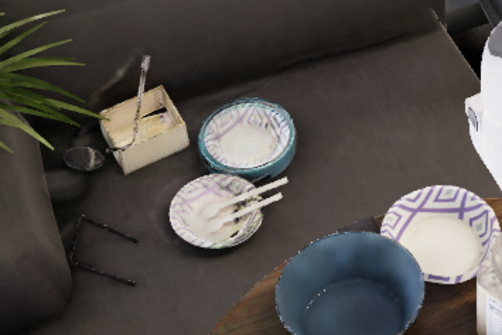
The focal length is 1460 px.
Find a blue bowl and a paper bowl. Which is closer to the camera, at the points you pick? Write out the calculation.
Blue bowl: pixel (345, 296), depth ≈ 177.9 cm
Paper bowl: pixel (200, 187), depth ≈ 271.1 cm
Compare the depths: 177.9 < 271.1
Closer: blue bowl
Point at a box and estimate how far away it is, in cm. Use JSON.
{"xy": [153, 140], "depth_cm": 275.7}
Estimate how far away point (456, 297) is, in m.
1.770
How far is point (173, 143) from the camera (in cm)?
279.0
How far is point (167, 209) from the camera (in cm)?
271.6
